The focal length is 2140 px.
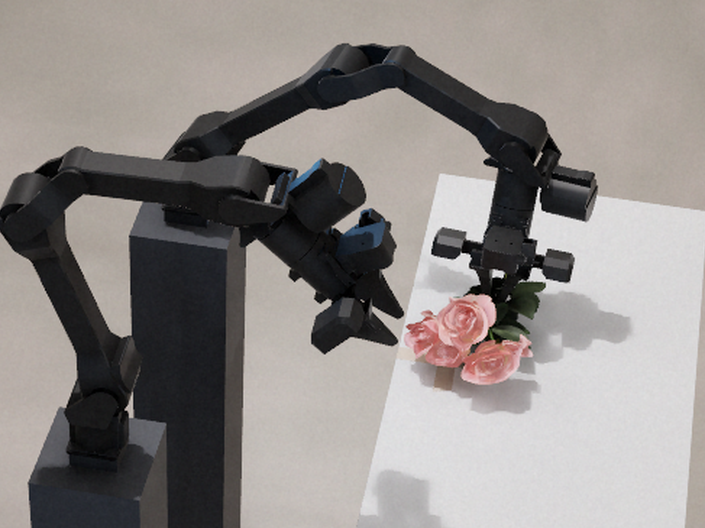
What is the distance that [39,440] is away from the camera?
146.51 inches

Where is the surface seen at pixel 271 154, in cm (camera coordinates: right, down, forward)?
(-16.7, -22.6, 440.4)

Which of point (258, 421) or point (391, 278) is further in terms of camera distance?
point (391, 278)

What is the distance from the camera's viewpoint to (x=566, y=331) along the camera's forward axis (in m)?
2.879

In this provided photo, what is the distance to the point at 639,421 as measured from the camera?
2748mm

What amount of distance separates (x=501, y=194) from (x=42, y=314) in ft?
4.705

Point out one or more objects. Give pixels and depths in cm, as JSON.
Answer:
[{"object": "pink rose bouquet", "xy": [443, 327], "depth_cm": 275.2}]

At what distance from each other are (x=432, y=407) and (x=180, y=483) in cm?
67.3

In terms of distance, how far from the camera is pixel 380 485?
2636mm

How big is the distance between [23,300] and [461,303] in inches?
58.00

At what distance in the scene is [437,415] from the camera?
107.81 inches

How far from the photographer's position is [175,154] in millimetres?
2933

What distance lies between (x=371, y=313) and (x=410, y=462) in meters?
0.333

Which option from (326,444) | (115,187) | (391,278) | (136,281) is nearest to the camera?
(115,187)

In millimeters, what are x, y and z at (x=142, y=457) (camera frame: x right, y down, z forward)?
(-261, 241, 2656)

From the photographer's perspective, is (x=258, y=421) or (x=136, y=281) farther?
(x=258, y=421)

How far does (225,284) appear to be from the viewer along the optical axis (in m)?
3.023

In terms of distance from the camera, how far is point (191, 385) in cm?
315.7
